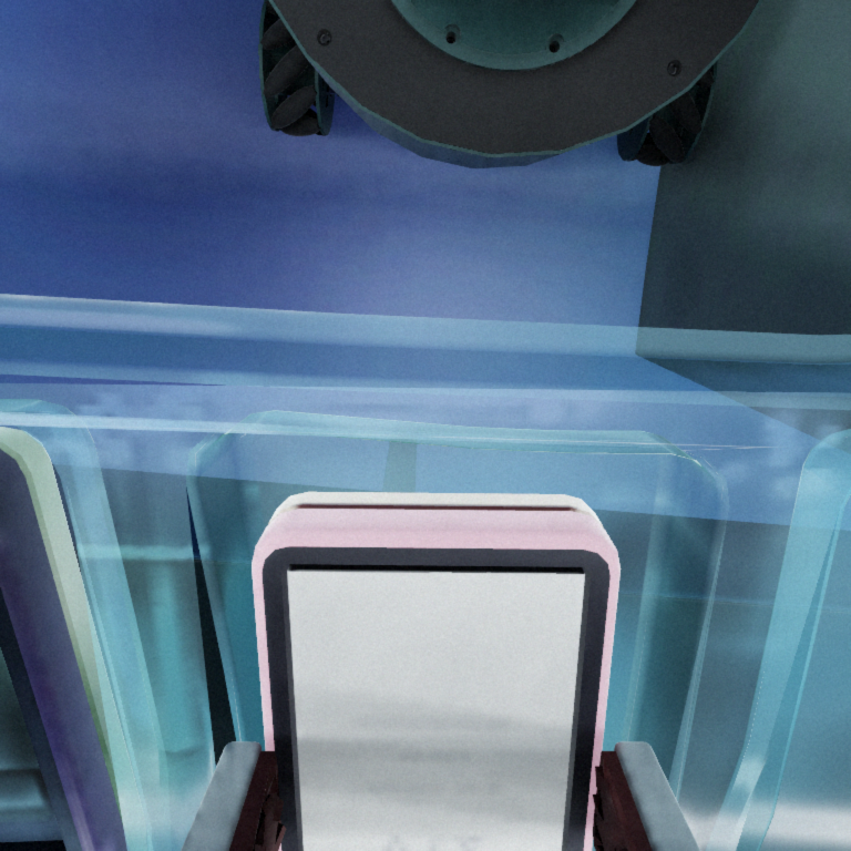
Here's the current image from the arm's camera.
end effector tip to pixel (2, 452) distance (centimeters): 8
depth at pixel (34, 592) (centimeters): 10
Euclidean distance to pixel (9, 716) from fingertips (centimeters): 7
pixel (34, 592) left-right offset from the fingertips (centimeters): 6 to the left
